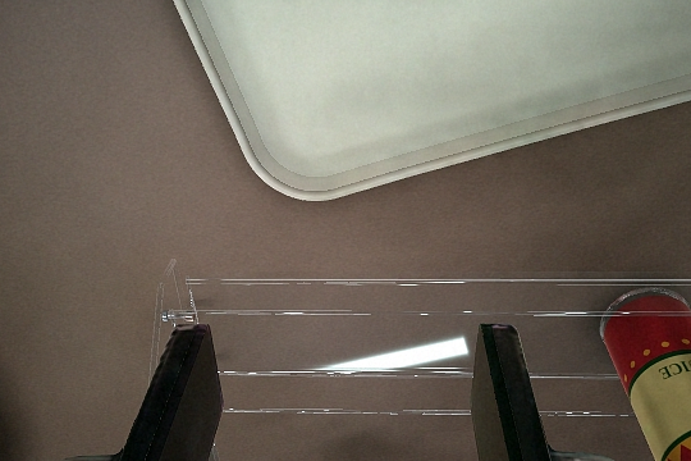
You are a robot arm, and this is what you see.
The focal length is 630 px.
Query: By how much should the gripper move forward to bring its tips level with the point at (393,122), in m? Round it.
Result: 0.18 meters
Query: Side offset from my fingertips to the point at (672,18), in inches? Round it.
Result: right by 5 inches
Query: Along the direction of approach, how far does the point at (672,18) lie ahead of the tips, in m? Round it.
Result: 0.18 meters
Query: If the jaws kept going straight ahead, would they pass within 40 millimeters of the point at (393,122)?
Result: yes
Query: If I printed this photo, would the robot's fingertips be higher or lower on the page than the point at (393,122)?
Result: lower
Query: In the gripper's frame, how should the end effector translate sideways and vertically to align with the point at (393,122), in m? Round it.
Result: right by 0.02 meters, down by 0.02 meters
